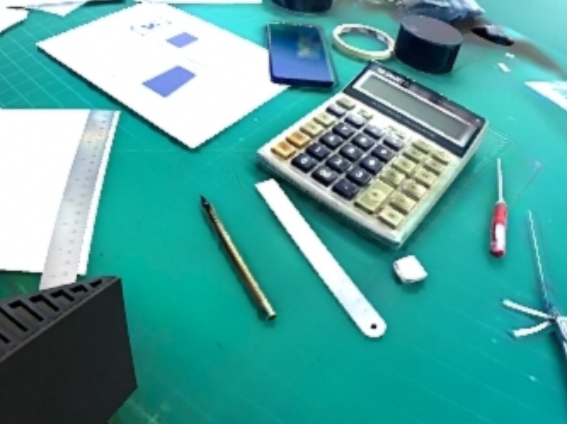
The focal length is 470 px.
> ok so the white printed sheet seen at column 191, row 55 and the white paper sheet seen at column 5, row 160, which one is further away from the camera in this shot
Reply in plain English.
Looks like the white printed sheet.
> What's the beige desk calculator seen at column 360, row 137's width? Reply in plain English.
Maybe 6.2 in.
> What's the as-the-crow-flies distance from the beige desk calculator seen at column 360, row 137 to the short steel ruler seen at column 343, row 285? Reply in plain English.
They're about 6.4 in apart.
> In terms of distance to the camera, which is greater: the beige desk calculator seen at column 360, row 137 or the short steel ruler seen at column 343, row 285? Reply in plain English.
The more distant is the beige desk calculator.
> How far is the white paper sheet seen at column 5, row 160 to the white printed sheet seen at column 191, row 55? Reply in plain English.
roughly 10.4 in
